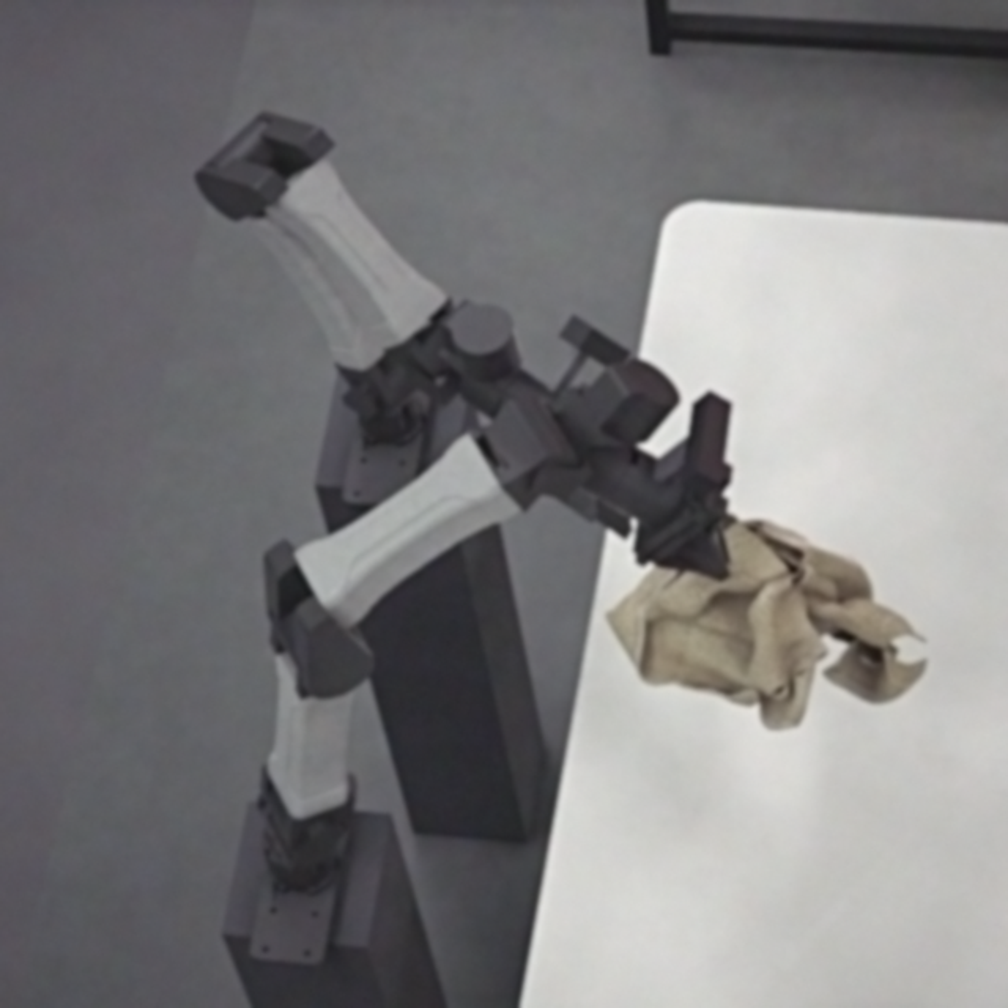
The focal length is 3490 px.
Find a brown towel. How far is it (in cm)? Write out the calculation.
Position in the image: (770, 633)
Endpoints: (708, 692), (857, 560)
Apparent size = sqrt((857 - 708)^2 + (692 - 560)^2) = 199 px
Real size: about 18.2 cm
Depth = focal length * real size / apparent size = 3490 * 18.2 / 199 = 319.2 cm
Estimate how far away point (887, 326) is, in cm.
355.6
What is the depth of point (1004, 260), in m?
3.584
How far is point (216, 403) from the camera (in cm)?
455.0
